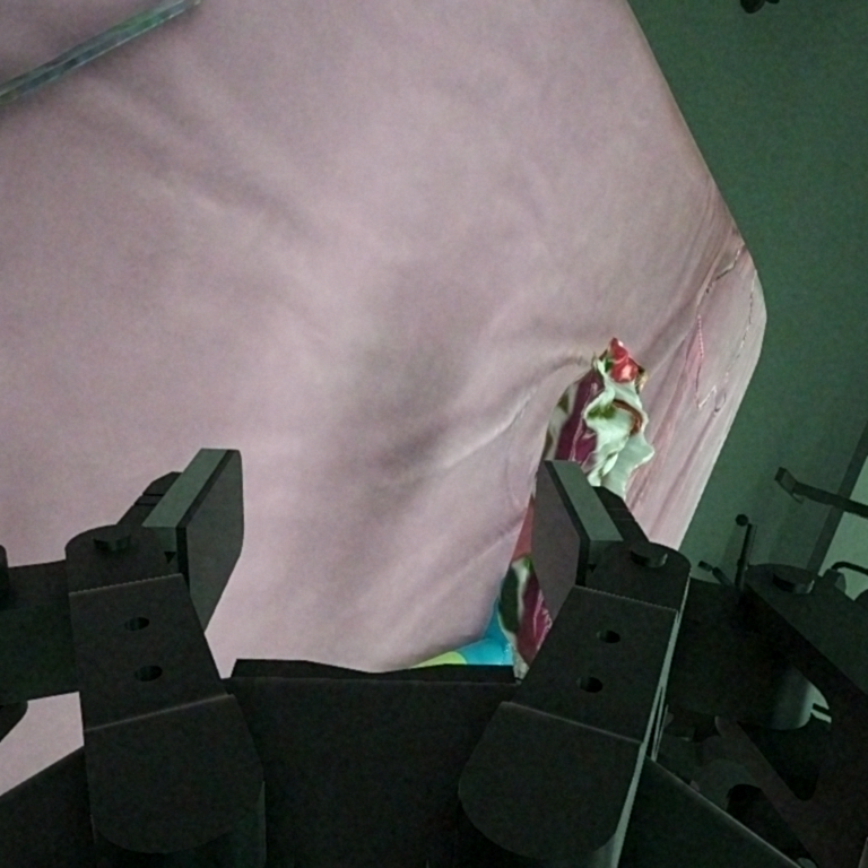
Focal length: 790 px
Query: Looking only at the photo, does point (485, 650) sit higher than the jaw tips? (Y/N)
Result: N
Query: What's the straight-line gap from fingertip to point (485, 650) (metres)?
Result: 0.313 m
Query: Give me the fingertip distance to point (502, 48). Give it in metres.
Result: 0.239 m
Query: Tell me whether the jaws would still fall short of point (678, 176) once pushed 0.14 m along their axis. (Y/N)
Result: Y
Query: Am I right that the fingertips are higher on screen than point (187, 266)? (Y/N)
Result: N
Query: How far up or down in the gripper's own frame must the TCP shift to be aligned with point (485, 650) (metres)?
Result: 0.197 m down
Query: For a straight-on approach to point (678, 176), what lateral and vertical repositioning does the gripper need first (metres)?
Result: 0.164 m right and 0.055 m up
